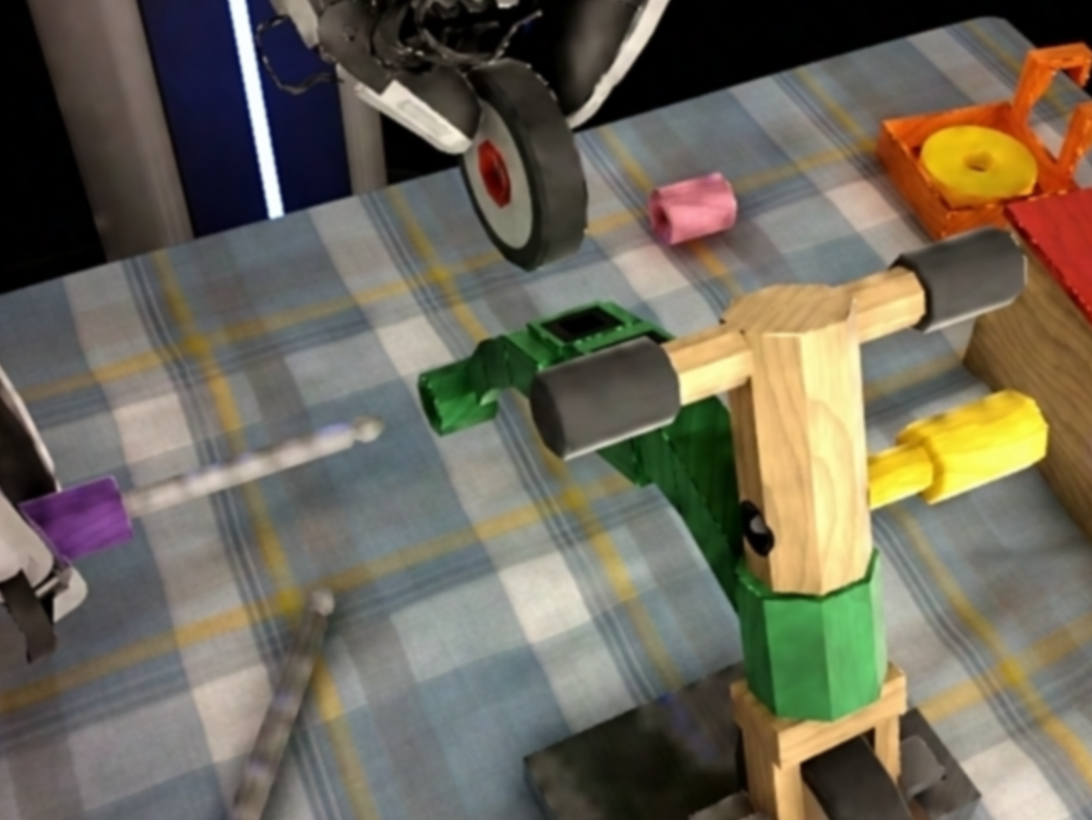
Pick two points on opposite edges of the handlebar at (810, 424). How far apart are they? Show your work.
Actual span ≈ 5.5 cm
Edge pixels: (761, 289), (865, 572)
Span in pixels = √((865 − 761)² + (572 − 289)²) = 302 px
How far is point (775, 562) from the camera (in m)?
0.251
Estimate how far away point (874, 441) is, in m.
0.441
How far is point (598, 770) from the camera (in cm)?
35.1
